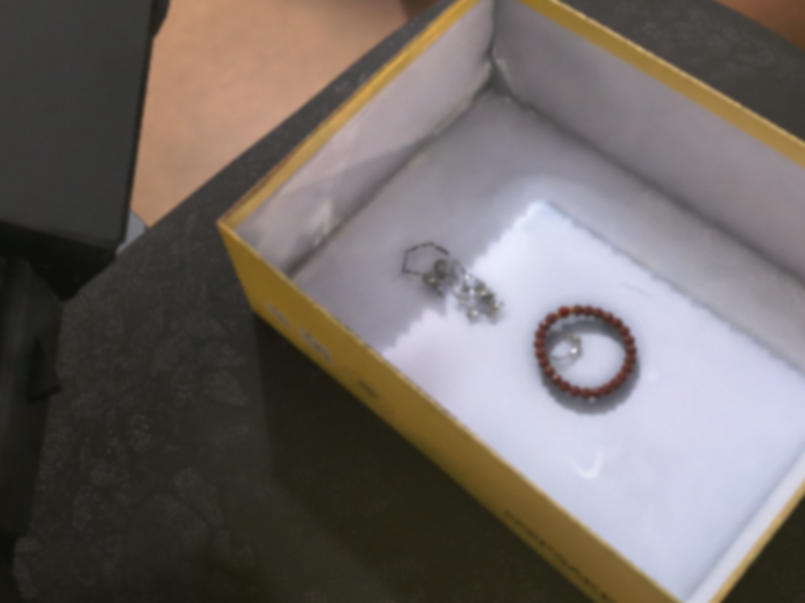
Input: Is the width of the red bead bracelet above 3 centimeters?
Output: yes
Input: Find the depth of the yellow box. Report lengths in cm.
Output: approx. 63.7 centimeters
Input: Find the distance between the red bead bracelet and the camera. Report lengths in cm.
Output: approx. 60.2 centimeters
